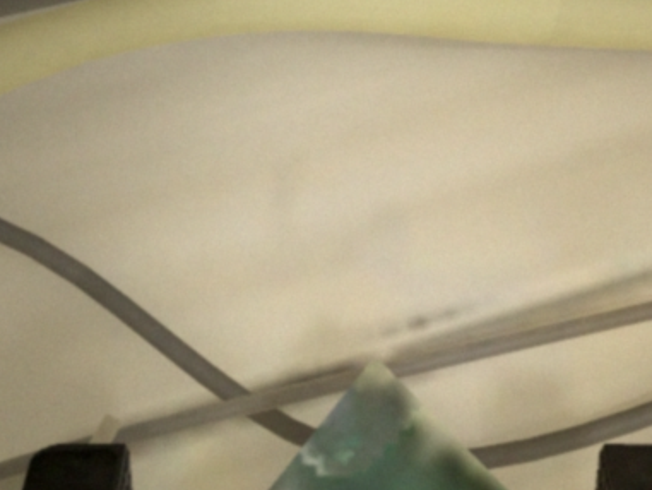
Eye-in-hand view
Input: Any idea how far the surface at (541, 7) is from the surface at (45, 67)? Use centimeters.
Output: 5.0
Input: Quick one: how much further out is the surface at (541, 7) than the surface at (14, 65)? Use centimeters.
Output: 2.7
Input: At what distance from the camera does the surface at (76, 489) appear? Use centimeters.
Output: 12.3
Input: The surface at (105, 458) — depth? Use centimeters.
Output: 12.6
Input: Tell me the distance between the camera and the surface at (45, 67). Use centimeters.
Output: 12.3
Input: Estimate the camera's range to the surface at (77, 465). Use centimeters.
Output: 12.5
